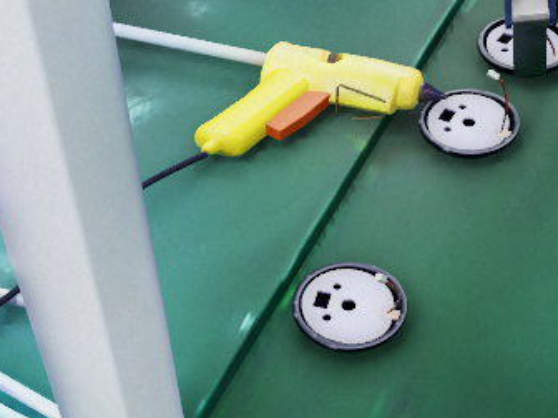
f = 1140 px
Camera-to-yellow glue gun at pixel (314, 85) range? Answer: approximately 77.3 cm
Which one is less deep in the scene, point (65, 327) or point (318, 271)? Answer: point (65, 327)
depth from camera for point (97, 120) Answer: approximately 42.4 cm
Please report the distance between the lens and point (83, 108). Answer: approximately 41.3 cm
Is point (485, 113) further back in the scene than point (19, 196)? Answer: yes
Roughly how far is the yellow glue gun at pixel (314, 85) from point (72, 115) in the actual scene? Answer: approximately 38.3 cm
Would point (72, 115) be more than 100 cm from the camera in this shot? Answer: no
